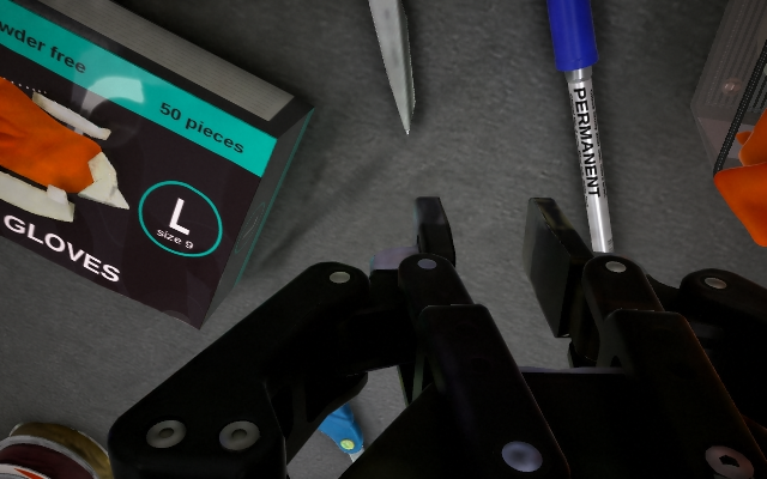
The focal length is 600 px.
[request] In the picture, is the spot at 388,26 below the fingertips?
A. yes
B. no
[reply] B
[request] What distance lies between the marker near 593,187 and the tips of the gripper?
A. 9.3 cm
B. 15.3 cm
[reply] B
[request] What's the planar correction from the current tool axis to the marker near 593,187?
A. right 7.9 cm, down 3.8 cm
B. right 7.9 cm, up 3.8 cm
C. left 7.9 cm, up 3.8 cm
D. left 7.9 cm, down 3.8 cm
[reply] A
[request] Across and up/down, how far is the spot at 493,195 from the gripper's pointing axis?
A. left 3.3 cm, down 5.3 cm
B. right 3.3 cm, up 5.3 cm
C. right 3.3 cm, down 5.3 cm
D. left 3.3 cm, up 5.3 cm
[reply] C
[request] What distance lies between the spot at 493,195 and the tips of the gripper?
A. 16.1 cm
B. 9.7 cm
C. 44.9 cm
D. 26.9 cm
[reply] A
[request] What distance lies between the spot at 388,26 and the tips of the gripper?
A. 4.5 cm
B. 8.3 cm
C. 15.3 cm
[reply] C
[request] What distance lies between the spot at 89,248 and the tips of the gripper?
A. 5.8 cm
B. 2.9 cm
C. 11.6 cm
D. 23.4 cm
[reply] D
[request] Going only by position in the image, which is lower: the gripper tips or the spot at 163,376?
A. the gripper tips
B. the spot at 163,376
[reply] B
